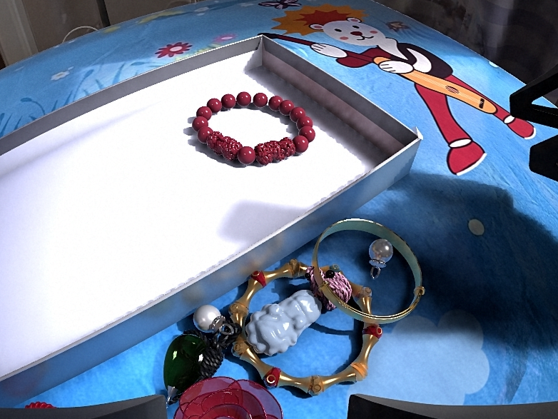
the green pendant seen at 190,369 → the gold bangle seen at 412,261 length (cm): 12.7
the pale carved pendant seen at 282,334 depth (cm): 14.7
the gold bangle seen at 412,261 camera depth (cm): 18.2
